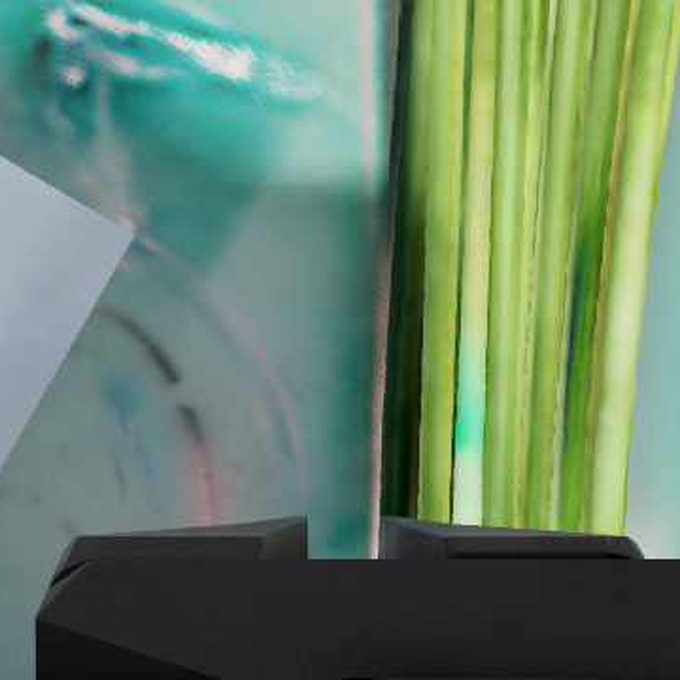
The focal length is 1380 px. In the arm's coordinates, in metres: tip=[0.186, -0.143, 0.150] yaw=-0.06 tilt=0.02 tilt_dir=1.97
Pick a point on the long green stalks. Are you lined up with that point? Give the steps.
Long green stalks: pixel (495, 444)
Spot straight below the gripper: (342, 447)
Gap right in the image ≈ 0.027 m
Gap up in the image ≈ 0.005 m
Image right, in the arm's axes = (cos(yaw), sin(yaw)) = (cos(-0.06), sin(-0.06)) = (0.998, -0.060)
Image up, in the arm's axes = (-sin(yaw), cos(yaw)) = (0.060, 0.998)
Move = gap right * image right + gap up * image up = 0.027 * (0.998, -0.060) + 0.005 * (0.060, 0.998) = (0.027, 0.003) m
New position = tip + move = (0.186, -0.143) + (0.027, 0.003) = (0.213, -0.140) m
Distance to move = sqrt(0.027^2 + 0.003^2) = 0.027 m
Lined up (within 0.02 m)? 0.027 >= 0.02, so no
